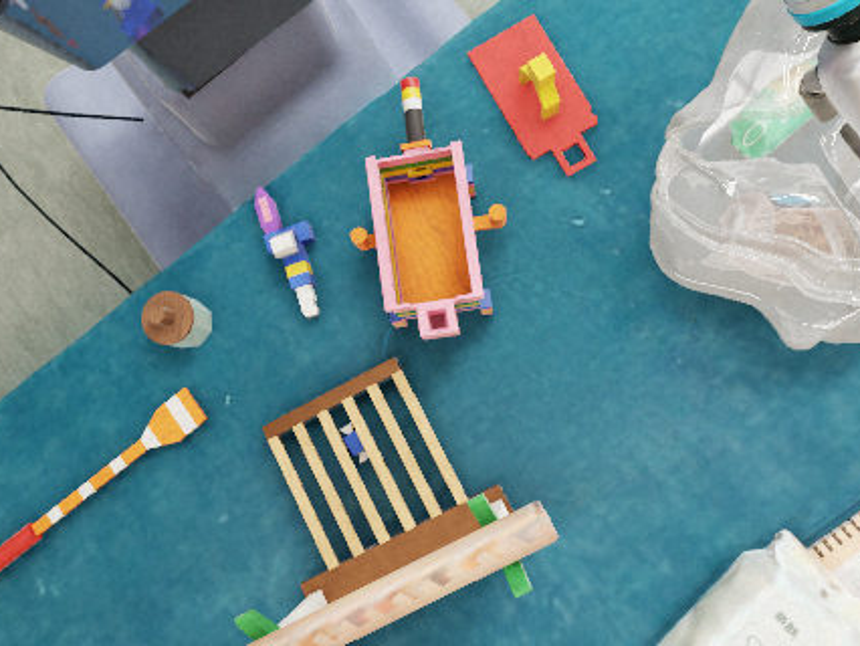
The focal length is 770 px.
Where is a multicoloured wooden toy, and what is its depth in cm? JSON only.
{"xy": [422, 253], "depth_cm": 68.5}
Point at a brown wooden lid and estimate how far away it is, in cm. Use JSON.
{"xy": [164, 317], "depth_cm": 68.4}
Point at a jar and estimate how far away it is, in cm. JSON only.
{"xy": [204, 317], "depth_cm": 73.8}
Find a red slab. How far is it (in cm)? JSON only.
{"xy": [511, 81], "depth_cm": 72.7}
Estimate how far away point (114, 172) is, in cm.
121.7
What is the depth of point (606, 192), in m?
0.705
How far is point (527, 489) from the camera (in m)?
0.687
